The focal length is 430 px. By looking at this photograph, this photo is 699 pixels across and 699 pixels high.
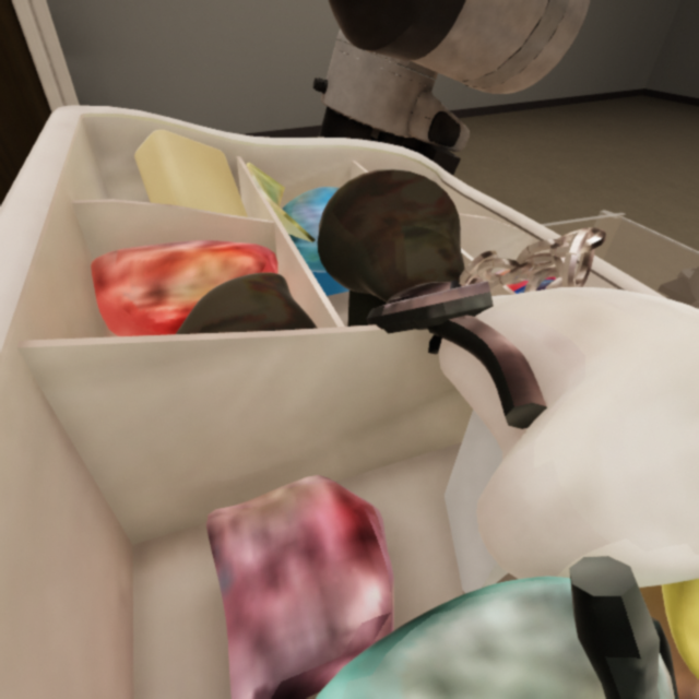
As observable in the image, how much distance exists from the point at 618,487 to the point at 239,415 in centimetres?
5.6

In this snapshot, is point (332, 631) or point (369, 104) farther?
point (369, 104)

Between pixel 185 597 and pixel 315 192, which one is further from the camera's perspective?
pixel 315 192

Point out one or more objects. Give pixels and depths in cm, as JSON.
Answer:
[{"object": "shiny silvery ornament", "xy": [578, 243], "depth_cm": 7.5}]

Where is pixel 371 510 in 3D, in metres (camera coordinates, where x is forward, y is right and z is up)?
(0.073, 0.004, -0.027)

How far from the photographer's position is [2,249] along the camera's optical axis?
0.065 meters

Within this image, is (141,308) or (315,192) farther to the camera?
(315,192)

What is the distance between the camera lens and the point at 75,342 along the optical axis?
0.185 feet

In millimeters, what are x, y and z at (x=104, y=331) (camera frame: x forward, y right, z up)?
(101, -57, 4)

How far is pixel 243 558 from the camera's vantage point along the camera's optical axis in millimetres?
62

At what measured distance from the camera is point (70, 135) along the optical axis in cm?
11.3

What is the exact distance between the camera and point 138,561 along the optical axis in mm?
84

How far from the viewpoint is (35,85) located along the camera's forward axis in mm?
730

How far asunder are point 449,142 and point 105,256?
0.355 metres

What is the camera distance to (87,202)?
0.321 ft

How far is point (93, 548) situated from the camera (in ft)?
0.211

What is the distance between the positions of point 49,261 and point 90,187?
0.204 ft

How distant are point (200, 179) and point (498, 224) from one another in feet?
0.314
